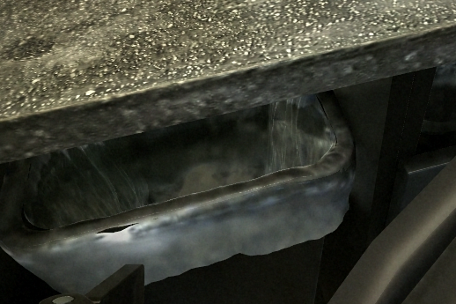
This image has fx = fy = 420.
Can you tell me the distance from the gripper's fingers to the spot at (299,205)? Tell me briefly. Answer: Looks like 12.1 inches.
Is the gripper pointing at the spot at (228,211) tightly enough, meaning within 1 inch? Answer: No
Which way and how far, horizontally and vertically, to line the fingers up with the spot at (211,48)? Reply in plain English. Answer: 1.5 inches to the left and 4.6 inches up in the tool frame.
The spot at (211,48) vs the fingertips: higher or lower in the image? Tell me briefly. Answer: In the image, the spot at (211,48) appears higher than the fingertips.
